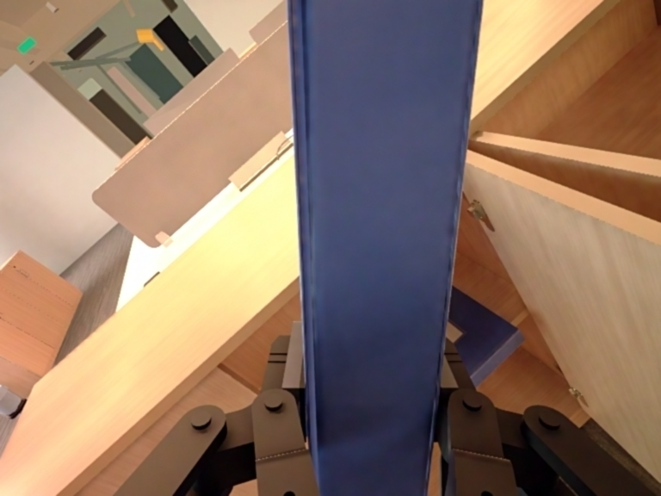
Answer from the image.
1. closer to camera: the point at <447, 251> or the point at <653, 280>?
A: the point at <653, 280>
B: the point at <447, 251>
B
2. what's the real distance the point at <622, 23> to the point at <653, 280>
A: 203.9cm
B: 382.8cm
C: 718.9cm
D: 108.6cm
D
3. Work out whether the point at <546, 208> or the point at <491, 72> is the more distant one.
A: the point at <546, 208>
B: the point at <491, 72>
B
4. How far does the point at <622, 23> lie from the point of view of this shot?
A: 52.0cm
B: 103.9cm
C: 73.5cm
B
